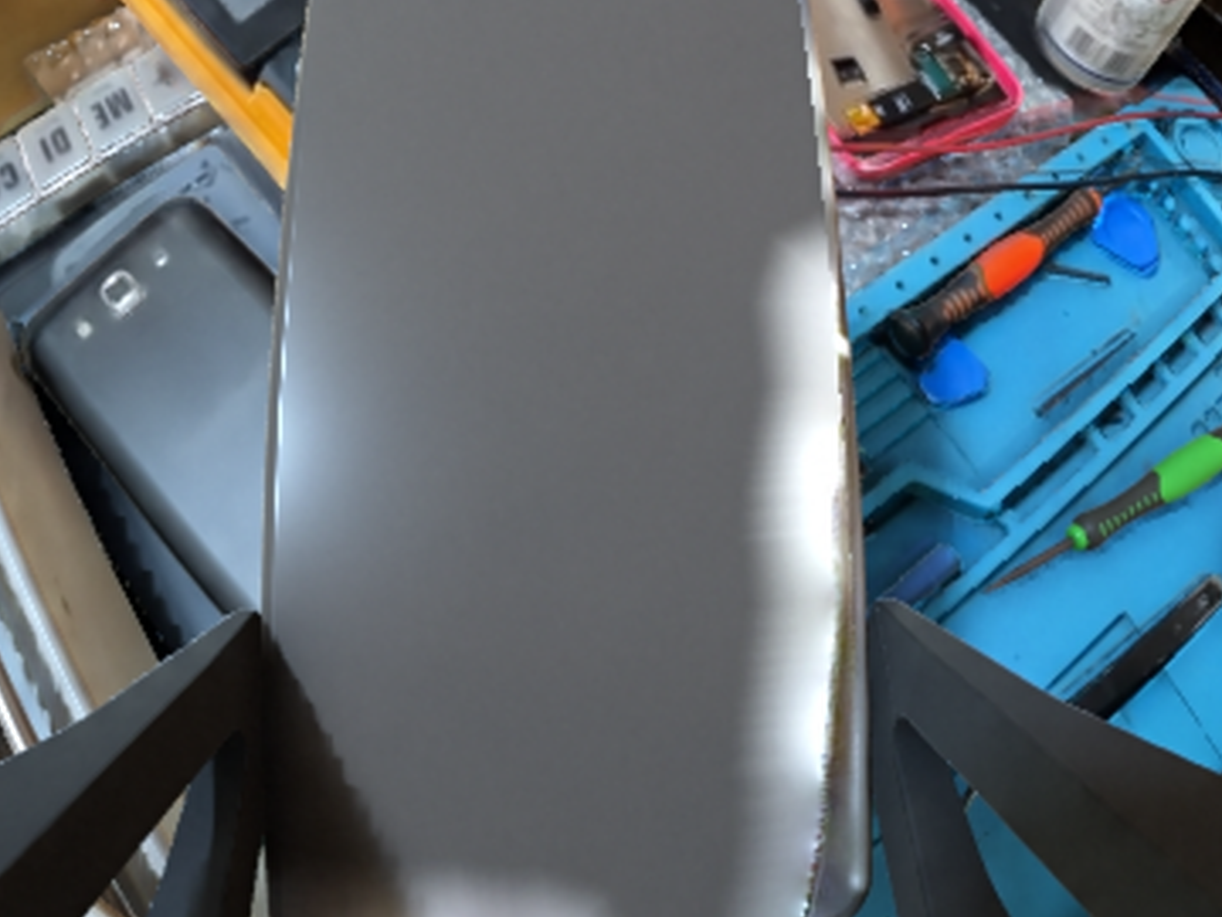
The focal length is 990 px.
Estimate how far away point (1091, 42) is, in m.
0.293
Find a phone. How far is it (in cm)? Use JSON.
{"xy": [527, 310], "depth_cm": 12.0}
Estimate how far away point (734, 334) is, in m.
0.121
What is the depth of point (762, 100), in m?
0.128
